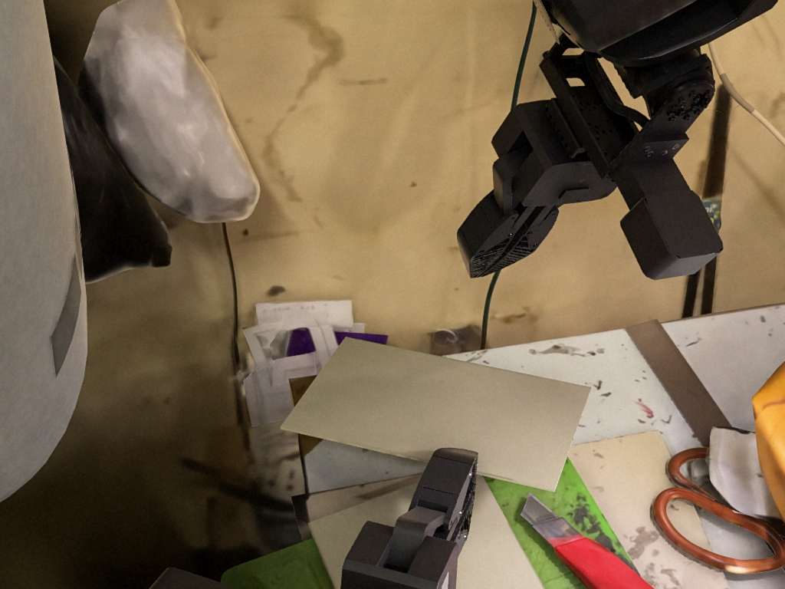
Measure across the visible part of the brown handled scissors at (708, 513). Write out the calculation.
Actual size ~ 9.8 cm
Edge pixels: (667, 472), (766, 572)
Apparent size = sqrt((766 - 667)**2 + (572 - 472)**2) = 141 px
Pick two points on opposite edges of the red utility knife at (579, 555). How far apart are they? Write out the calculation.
Actual size ~ 2.6 cm
Edge pixels: (568, 568), (593, 539)
Apparent size = sqrt((593 - 568)**2 + (568 - 539)**2) = 38 px
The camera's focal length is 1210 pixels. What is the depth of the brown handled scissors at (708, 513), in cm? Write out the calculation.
Depth = focal length * actual size / apparent size = 1210 * 9.8 / 141 = 84.1 cm
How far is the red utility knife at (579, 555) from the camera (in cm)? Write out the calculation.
Depth = focal length * actual size / apparent size = 1210 * 2.6 / 38 = 82.8 cm
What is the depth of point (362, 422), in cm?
83.8
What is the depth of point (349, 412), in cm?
84.7
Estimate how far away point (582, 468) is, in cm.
89.8
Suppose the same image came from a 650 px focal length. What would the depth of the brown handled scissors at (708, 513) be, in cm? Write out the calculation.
Depth = focal length * actual size / apparent size = 650 * 9.8 / 141 = 45.2 cm
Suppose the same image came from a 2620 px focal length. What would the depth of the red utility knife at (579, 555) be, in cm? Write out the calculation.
Depth = focal length * actual size / apparent size = 2620 * 2.6 / 38 = 179.3 cm
